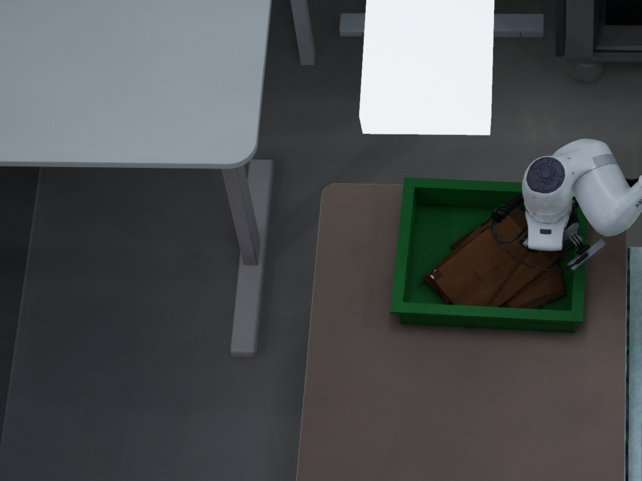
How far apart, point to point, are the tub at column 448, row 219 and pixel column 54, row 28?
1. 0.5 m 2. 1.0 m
2.
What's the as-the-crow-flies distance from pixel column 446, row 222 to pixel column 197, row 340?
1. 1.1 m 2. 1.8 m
1.
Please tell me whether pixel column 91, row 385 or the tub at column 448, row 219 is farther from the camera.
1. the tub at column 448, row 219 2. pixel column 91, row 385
2.
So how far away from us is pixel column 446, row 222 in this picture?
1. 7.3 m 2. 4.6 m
2.
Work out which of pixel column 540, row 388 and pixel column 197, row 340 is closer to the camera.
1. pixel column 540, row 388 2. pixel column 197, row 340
1.
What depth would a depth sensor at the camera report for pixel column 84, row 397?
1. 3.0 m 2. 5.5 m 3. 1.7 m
2.
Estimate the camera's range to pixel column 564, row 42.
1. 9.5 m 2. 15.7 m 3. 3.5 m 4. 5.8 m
4.
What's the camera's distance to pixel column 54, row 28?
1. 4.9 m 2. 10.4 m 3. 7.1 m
1.
